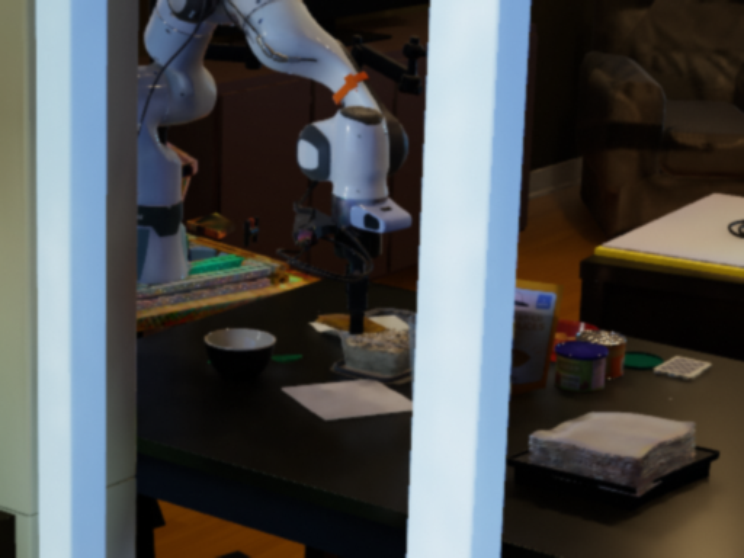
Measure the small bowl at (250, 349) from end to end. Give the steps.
Actual size ≈ 10.1 cm
Edge pixels: (208, 355), (271, 355)
Apparent size = 271 - 208 = 63 px
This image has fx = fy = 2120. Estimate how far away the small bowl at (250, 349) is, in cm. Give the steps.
Distance = focal length * actual size / apparent size = 2120 * 10.1 / 63 = 339.9 cm
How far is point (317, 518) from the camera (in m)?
2.997
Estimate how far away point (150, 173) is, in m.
3.793
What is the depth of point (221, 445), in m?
3.099
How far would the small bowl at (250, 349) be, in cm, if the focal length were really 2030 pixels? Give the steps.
Distance = focal length * actual size / apparent size = 2030 * 10.1 / 63 = 325.4 cm
